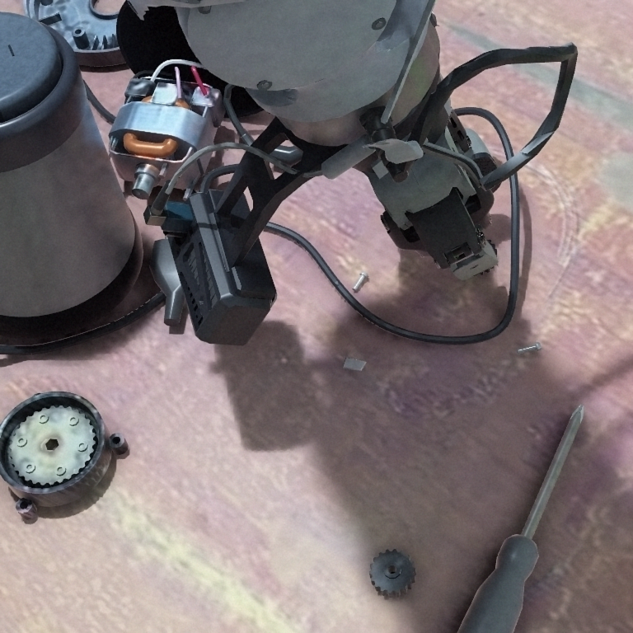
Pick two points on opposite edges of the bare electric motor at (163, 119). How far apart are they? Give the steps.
True size ≈ 6.9 cm
Endpoints: (112, 160), (207, 84)
Size in pixels = √((207 - 112)² + (160 - 84)²) = 122 px
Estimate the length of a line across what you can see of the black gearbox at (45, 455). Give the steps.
True size ≈ 5.6 cm
Endpoints: (11, 490), (94, 407)
Size in pixels = √((94 - 11)² + (490 - 407)²) = 117 px
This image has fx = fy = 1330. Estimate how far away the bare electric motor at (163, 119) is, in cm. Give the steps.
Distance = focal length · true size / size in pixels = 1330 · 6.9 / 122 = 75.2 cm
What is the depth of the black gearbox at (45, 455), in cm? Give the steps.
Distance = focal length · true size / size in pixels = 1330 · 5.6 / 117 = 63.7 cm
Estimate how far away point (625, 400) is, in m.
0.642
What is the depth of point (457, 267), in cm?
62.9
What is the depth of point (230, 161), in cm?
74.9
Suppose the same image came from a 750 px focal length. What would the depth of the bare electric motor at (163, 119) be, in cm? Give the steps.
Distance = focal length · true size / size in pixels = 750 · 6.9 / 122 = 42.4 cm
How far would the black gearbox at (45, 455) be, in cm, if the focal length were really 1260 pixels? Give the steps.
Distance = focal length · true size / size in pixels = 1260 · 5.6 / 117 = 60.3 cm
